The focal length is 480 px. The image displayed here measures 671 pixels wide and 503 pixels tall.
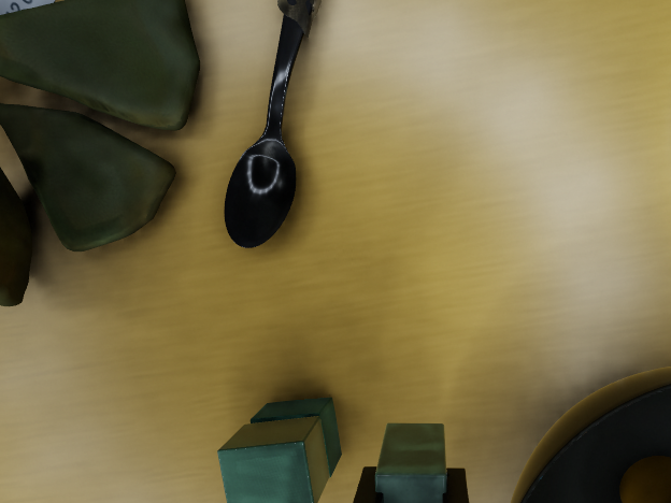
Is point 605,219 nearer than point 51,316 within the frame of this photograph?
Yes

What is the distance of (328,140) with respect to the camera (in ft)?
0.78

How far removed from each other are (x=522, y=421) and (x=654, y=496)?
6.7 cm

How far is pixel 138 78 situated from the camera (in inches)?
9.62

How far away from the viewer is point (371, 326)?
9.47 inches

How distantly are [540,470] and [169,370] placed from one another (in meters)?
0.19

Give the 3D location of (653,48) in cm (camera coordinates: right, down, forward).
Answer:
(14.5, -9.2, 19.8)

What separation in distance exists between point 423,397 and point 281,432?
7.3 centimetres

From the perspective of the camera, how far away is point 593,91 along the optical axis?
20.6 centimetres

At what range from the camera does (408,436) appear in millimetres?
139

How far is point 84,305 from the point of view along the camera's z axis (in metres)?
0.28

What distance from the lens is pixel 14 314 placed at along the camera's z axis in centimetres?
28.7

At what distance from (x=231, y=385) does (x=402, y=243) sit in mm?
117

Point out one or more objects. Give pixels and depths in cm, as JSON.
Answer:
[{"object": "big teal block", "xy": [252, 484], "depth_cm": 20.4}, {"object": "black spoon", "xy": [273, 168], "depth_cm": 24.4}]

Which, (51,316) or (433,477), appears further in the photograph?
(51,316)

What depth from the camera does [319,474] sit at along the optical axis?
21.1 centimetres

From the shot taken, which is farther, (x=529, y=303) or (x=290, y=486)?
(x=529, y=303)

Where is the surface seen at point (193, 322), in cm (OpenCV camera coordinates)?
(-6.9, 3.8, 26.4)
